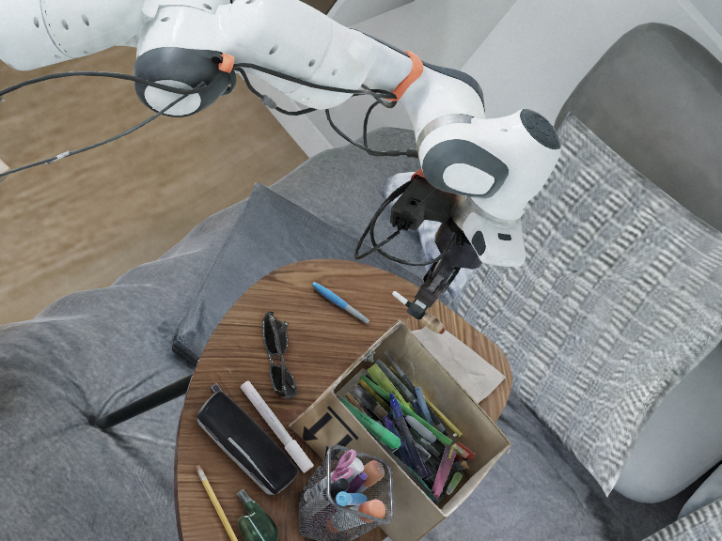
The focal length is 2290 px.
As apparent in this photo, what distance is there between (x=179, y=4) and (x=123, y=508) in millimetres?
975

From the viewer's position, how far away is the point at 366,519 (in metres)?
2.977

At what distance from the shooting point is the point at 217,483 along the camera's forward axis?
2.991m

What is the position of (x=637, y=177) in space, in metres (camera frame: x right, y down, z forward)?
(0.470, -0.159, 3.884)

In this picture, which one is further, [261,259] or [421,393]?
[261,259]

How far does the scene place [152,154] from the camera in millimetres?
4644

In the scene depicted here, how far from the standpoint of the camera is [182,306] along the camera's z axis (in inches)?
150.21

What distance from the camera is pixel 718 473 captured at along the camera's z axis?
4.072 m

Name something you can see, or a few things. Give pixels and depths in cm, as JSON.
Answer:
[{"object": "yellow thin stick", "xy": [225, 519], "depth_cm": 295.4}, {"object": "green correction tape dispenser", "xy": [259, 523], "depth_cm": 297.2}, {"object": "folded sunglasses", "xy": [274, 331], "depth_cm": 316.7}, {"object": "pen holder", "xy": [321, 533], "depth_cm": 300.9}]

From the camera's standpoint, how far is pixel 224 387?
3090mm

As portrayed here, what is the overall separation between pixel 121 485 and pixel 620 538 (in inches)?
37.46

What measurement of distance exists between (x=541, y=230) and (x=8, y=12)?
1336 millimetres

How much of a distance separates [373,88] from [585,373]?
986mm

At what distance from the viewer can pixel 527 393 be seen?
3860mm

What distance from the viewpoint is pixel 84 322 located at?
370.8cm

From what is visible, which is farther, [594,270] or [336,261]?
[594,270]

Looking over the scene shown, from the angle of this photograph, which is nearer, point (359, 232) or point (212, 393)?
point (212, 393)

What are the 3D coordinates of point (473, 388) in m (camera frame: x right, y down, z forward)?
(0.164, 0.172, 3.336)
